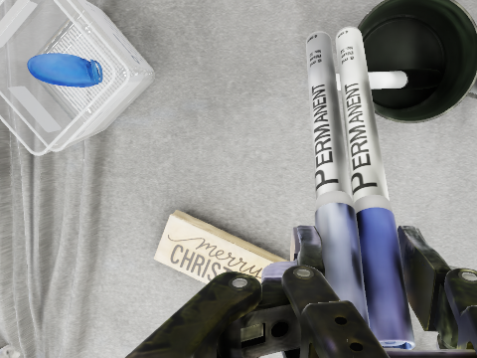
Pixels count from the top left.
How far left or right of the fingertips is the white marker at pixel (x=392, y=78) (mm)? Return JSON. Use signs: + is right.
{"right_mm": 50}
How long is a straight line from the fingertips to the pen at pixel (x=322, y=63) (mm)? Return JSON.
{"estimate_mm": 101}
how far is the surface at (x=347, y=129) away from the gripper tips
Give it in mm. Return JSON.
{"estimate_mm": 57}
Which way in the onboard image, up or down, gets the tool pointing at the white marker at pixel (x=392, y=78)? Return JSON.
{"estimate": "up"}
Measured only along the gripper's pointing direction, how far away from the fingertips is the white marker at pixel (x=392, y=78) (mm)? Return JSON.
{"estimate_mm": 149}
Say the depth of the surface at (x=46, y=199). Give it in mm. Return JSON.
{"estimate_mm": 456}
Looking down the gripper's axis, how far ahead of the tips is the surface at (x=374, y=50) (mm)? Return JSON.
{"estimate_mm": 213}
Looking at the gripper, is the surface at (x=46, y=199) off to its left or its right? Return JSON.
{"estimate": "left"}
